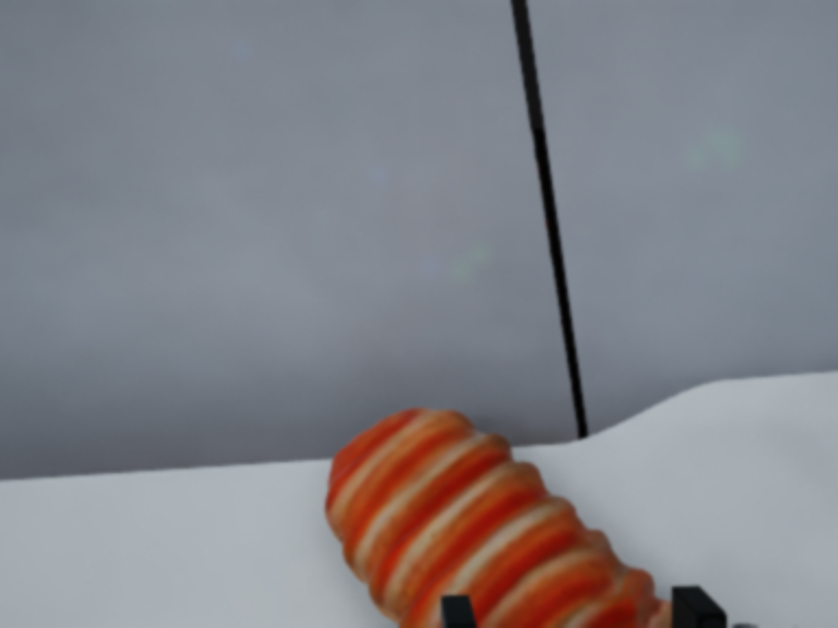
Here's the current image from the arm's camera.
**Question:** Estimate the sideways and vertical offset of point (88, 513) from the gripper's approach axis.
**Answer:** left by 16.5 cm; down by 1.3 cm

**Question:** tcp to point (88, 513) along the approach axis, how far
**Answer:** 14.2 cm

